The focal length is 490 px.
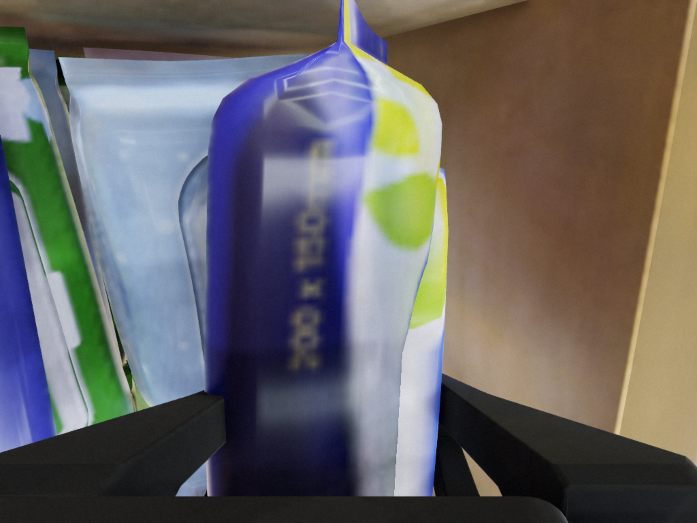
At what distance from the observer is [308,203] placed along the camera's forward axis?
90mm

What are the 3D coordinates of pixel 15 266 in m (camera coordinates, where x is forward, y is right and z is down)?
(0.134, -0.091, 0.001)

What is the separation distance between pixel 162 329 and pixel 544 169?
0.142 meters

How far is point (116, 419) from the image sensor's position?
7.8 centimetres

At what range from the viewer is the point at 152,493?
0.066 metres

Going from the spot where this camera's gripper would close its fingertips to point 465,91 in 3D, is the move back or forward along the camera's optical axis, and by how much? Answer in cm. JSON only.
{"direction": "forward", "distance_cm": 3.4}

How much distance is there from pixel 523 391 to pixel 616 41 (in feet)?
0.355

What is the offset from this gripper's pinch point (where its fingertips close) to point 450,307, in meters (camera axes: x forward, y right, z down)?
(0.064, 0.043, -0.017)

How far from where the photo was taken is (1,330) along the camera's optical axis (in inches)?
5.19

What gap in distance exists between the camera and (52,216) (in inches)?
6.69

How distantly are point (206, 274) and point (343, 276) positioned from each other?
1.06 inches

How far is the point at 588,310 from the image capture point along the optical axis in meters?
0.135

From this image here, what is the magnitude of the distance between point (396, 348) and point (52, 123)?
0.200m

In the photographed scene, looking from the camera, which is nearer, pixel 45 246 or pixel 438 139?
pixel 438 139

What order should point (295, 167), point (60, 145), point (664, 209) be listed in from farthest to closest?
point (60, 145) → point (664, 209) → point (295, 167)

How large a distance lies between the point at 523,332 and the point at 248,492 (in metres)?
0.102

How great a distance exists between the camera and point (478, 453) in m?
0.084

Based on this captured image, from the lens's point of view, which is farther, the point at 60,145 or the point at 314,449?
the point at 60,145

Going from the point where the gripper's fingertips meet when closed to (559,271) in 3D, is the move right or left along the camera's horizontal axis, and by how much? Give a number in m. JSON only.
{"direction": "right", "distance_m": 0.063}

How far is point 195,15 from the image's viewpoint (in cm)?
16.8

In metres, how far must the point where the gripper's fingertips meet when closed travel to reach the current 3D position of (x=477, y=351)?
0.072

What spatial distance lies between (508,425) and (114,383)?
0.592 feet

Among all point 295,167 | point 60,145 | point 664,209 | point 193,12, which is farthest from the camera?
point 60,145

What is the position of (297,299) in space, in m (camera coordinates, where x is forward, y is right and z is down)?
(0.093, -0.010, 0.007)

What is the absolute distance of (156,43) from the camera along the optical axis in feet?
0.791

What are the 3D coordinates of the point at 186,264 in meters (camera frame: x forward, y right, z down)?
(0.177, -0.059, 0.001)
